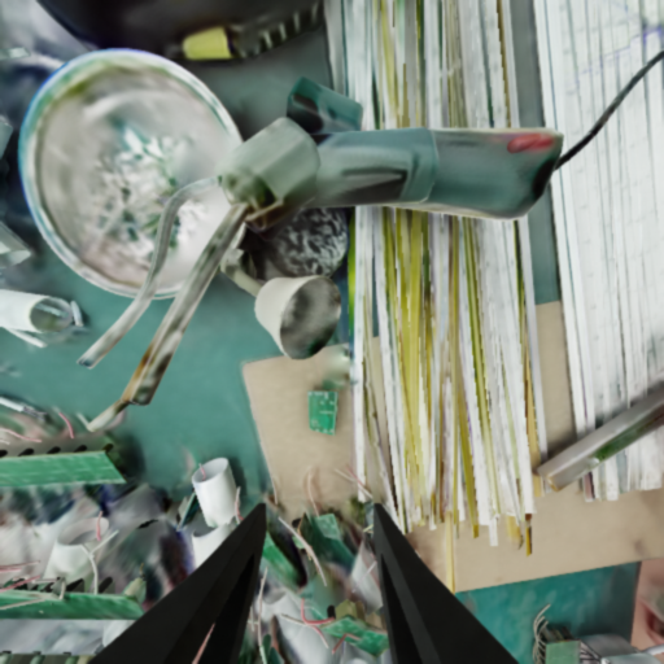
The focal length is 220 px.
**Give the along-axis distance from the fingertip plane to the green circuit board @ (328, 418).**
approximately 0.079 m

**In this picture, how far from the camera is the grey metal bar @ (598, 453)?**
approximately 0.169 m

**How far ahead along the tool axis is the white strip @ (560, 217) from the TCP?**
approximately 0.090 m

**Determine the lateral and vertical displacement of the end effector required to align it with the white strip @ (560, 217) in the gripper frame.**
0.174 m right and 0.152 m up

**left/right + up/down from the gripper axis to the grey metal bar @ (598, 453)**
0.211 m right and 0.025 m down

